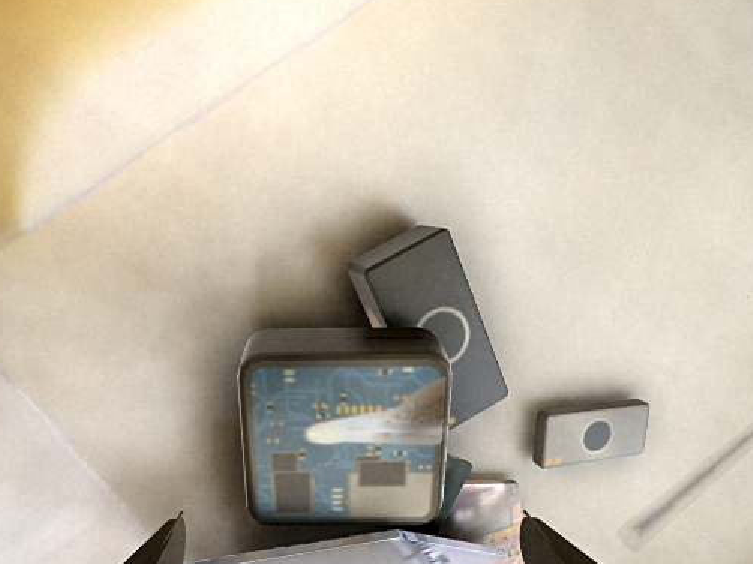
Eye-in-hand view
<question>Determine the physical width of the blue circuit-board block at pixel (x=305, y=414). (in cm) Answer in a sentence.</question>
<answer>Measured across, the blue circuit-board block at pixel (x=305, y=414) comes to 3.9 cm.</answer>
